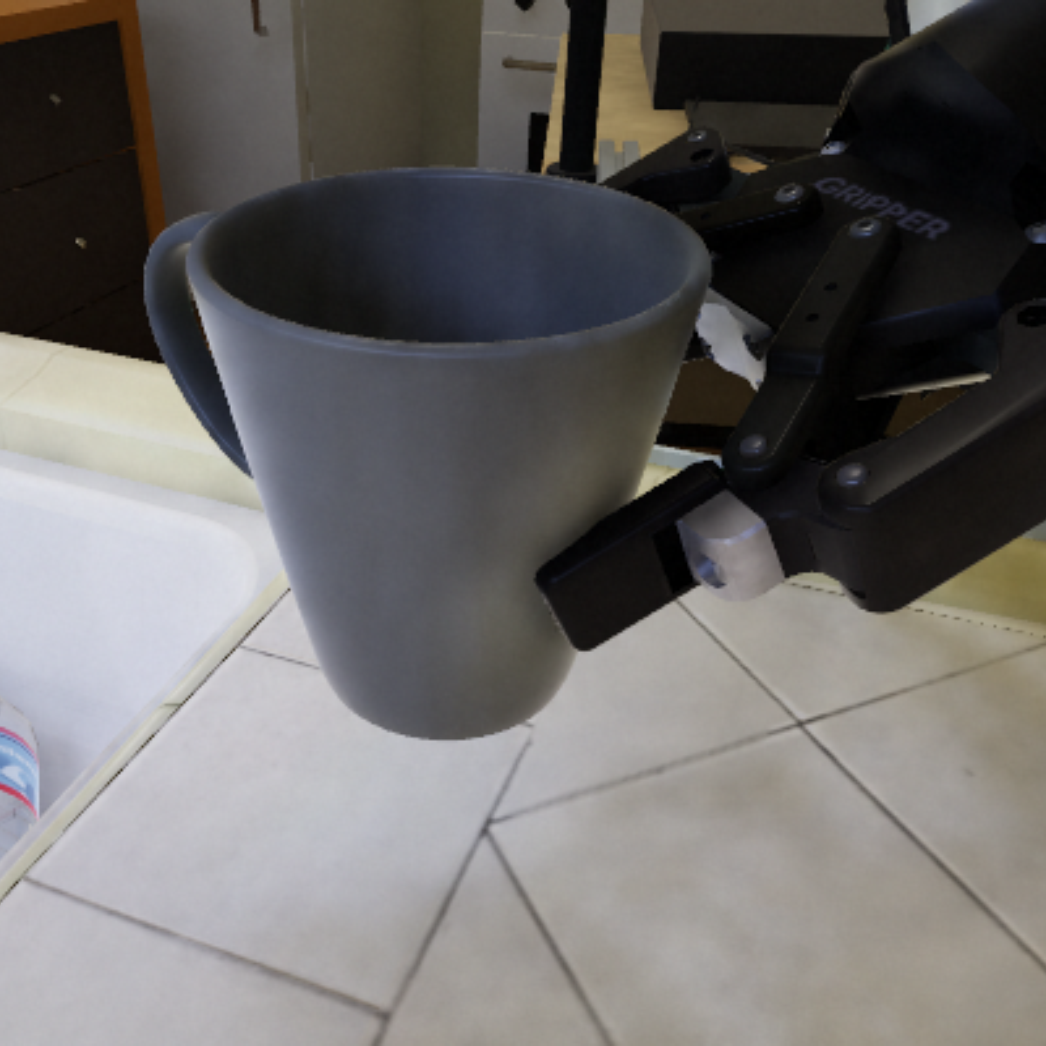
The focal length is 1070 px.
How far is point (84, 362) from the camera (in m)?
0.536
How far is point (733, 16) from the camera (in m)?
1.357
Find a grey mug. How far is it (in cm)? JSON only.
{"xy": [364, 375], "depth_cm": 16.0}
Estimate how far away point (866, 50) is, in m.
1.253
